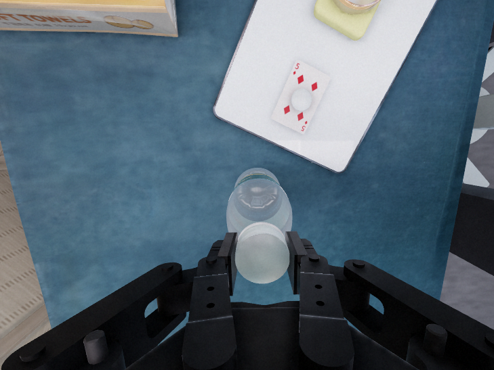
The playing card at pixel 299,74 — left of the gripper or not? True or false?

False

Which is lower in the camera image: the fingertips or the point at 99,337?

In the camera image, the point at 99,337 appears lower than the fingertips.

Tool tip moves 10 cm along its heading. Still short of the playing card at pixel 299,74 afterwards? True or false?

True

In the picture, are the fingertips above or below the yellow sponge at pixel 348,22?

In the picture, the fingertips are below the yellow sponge at pixel 348,22.

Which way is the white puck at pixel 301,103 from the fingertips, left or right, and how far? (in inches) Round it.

Estimate: 2 in right.

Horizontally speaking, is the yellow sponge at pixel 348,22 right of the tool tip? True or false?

True

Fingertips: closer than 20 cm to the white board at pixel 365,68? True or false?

False

